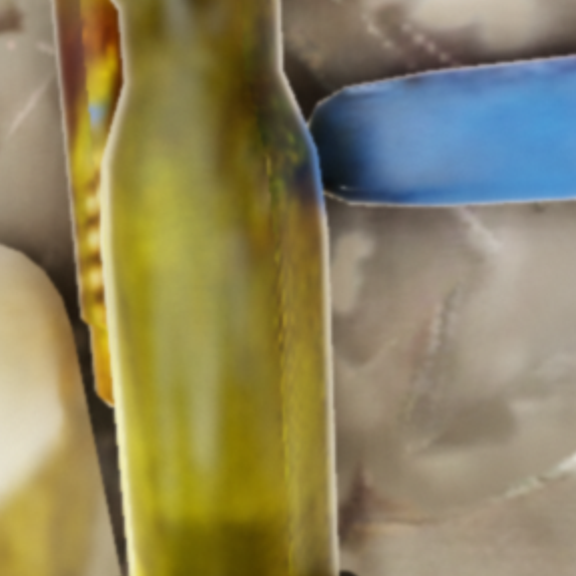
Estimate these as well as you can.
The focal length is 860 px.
[request] Depth reading at the surface at <173, 328>, in centimeters? Reply in plain English.
[reply] 8.6 cm.
[request] Q: distance between the surface at <181, 402> and the surface at <31, 396>, in centimeters? Reply in plain English.
[reply] They're about 3.1 cm apart.
[request] In this picture, how far from the camera is the surface at <181, 402>, in centimeters? Reply in plain English.
[reply] Maybe 8.8 cm.
